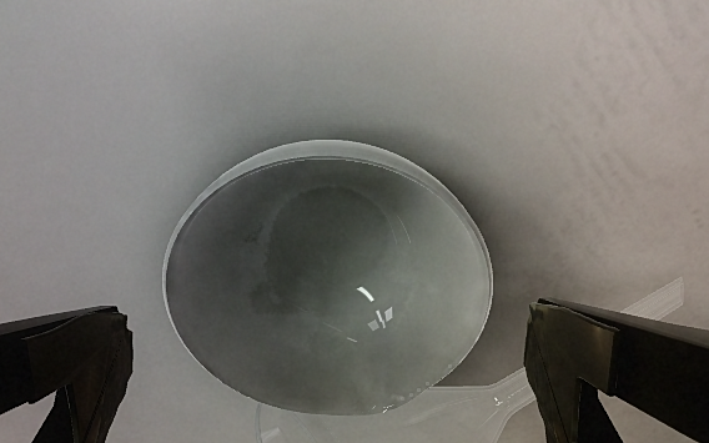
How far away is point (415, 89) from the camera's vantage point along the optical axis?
12.1 centimetres

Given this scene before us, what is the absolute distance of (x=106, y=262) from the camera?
14.2 centimetres

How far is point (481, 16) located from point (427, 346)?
0.07 meters

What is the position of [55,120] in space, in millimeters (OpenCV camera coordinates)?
(-63, -21, 123)

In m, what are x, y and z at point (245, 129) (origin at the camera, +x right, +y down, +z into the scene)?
(-0.023, -0.020, 0.125)

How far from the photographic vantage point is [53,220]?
0.444ft

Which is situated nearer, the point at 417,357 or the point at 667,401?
the point at 667,401

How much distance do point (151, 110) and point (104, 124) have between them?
1.1cm

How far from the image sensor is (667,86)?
12.1 cm

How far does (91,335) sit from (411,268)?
0.236ft

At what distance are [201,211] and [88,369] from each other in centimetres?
3.5

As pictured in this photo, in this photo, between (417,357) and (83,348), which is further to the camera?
(417,357)

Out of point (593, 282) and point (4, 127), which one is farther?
point (593, 282)

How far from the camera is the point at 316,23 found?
0.374ft

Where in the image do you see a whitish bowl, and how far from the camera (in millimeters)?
(252, 290), 137 millimeters

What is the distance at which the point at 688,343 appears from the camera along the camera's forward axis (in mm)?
61

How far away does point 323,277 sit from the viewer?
0.464 ft

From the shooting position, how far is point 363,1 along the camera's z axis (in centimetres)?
11.2
